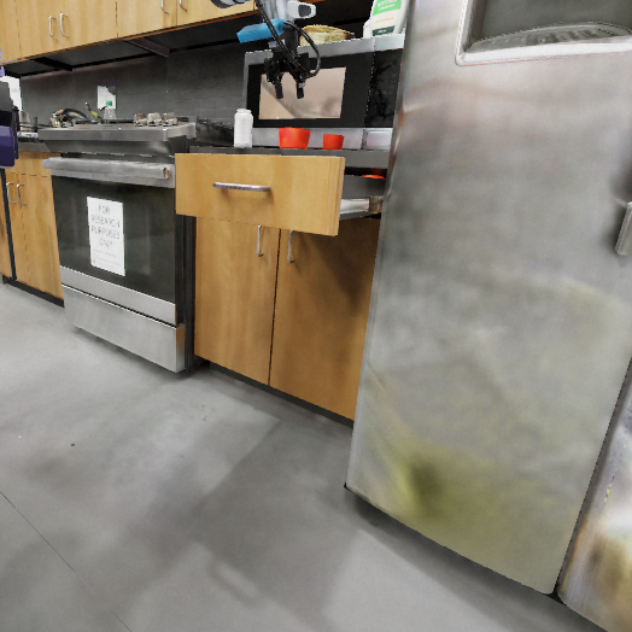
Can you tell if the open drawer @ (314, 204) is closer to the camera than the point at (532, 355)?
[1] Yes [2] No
1
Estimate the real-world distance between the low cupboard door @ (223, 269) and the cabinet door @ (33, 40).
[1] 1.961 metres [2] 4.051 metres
1
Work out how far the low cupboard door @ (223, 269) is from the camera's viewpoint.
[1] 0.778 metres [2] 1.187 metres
2
